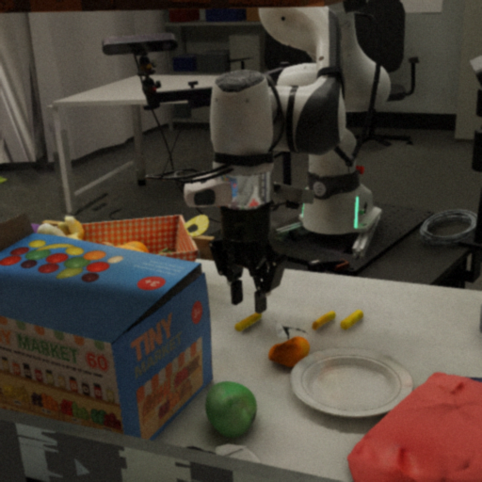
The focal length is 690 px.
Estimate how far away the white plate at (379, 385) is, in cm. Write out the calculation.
Real size ≈ 15.8 cm
Edges: (290, 376), (413, 388)
Size in the image = sqrt((413 - 290)^2 + (388 - 376)^2) = 124 px
Depth = focal length * real size / size in the image = 690 * 15.8 / 124 = 87.9 cm
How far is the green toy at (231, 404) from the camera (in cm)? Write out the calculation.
Real size ≈ 6.6 cm
Edges: (231, 381), (231, 437)
Size in the image = 437 - 381 = 56 px
Depth = focal length * real size / size in the image = 690 * 6.6 / 56 = 81.3 cm
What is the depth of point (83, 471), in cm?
73.1
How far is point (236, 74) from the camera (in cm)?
95.3
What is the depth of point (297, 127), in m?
0.986
